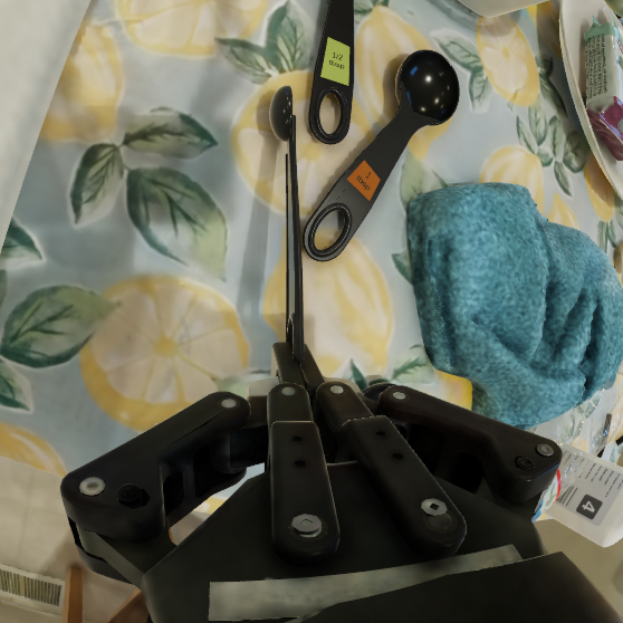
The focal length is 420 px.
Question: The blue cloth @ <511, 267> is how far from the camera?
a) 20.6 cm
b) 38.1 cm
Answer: a

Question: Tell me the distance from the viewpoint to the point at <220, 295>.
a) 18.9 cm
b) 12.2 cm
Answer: a

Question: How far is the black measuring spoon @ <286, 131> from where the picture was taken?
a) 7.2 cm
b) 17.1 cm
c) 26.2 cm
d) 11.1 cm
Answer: b

